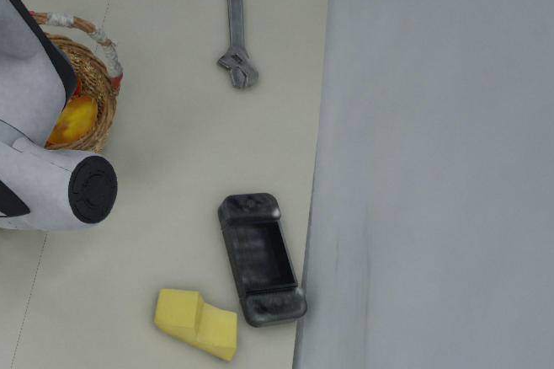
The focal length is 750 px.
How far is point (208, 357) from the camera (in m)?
1.060
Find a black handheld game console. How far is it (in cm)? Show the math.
Pixel: (254, 274)
Edge pixels: (242, 193), (279, 324)
Apparent size = sqrt((279 - 242)^2 + (324 - 193)^2) = 136 px
Physical size: about 20.8 cm
Depth = focal length * physical size / apparent size = 750 * 20.8 / 136 = 114.7 cm
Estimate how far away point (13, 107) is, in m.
0.726
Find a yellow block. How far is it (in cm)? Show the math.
Pixel: (189, 308)
Edge pixels: (157, 301), (236, 336)
Apparent size = sqrt((236 - 157)^2 + (336 - 301)^2) = 86 px
Physical size: about 12.0 cm
Depth = focal length * physical size / apparent size = 750 * 12.0 / 86 = 104.7 cm
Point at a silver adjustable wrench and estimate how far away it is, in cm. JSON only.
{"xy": [238, 73], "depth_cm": 129.3}
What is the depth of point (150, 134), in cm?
119.3
